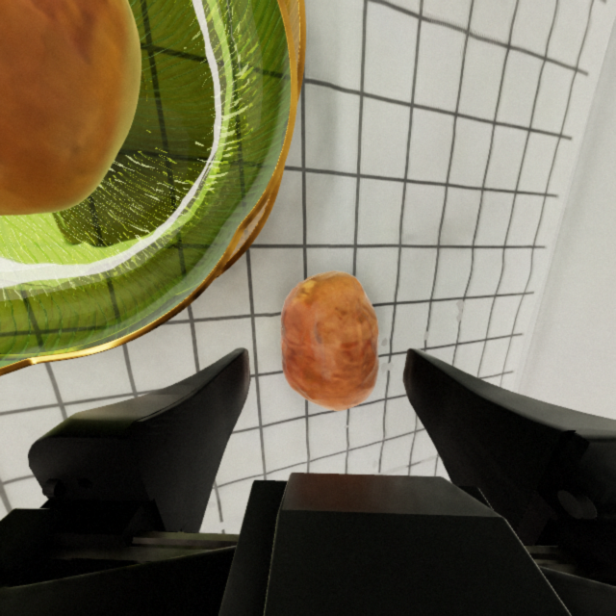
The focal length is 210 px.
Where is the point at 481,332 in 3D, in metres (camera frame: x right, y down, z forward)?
(0.181, 0.026, 0.217)

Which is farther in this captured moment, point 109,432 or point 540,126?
point 540,126

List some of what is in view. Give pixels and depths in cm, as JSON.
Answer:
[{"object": "orange brown potato", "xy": [312, 341], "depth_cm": 10.7}]

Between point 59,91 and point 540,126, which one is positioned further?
point 540,126

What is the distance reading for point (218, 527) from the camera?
0.600 ft

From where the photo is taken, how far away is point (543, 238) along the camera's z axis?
20.9 cm

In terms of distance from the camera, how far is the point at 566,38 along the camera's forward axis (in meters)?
0.165

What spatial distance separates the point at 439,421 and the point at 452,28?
9.64 inches

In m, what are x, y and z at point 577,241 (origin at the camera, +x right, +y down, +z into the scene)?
(0.271, -0.067, 0.209)

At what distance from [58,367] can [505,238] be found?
35.8cm

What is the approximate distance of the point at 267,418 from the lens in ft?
0.558

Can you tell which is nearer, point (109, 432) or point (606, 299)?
point (109, 432)

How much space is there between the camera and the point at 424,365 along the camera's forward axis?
0.301 feet

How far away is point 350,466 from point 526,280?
26.1 cm

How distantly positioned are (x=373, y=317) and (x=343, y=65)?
0.156m

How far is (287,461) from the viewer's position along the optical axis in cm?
18.3

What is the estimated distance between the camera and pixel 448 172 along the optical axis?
0.164 metres

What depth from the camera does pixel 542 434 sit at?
0.046 metres
